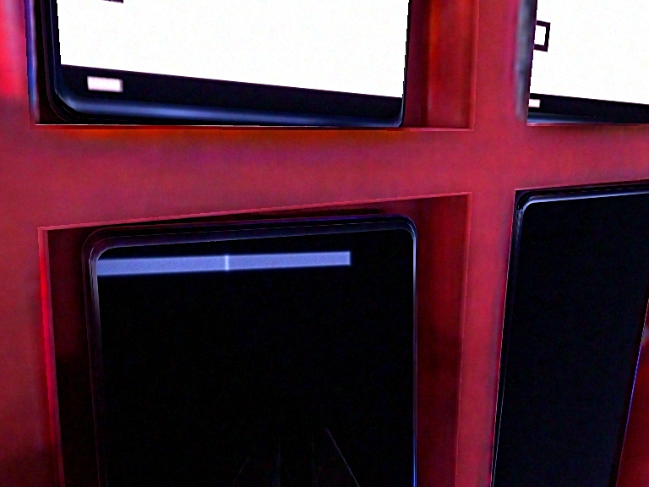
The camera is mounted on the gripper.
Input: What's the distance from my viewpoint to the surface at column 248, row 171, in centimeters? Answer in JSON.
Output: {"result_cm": 8.9}
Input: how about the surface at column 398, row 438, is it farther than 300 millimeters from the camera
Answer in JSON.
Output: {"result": false}
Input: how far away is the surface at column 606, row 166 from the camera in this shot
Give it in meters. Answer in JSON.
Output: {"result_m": 0.141}
